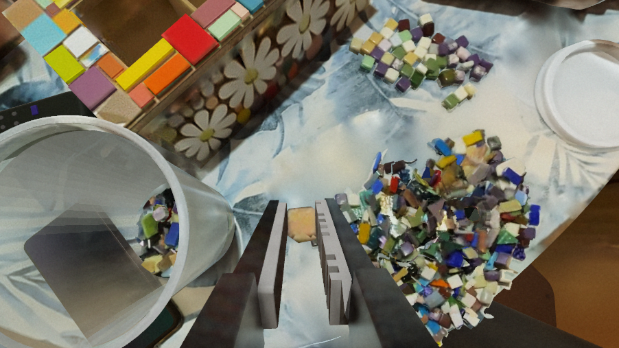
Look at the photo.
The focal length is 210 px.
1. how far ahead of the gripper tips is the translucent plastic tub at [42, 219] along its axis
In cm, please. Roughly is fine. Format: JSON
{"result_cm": 4}
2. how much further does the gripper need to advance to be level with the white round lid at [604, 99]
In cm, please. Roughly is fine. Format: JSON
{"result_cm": 17}
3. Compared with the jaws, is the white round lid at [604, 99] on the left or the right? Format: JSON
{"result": "right"}
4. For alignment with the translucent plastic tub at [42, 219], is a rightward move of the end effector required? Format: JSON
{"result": false}
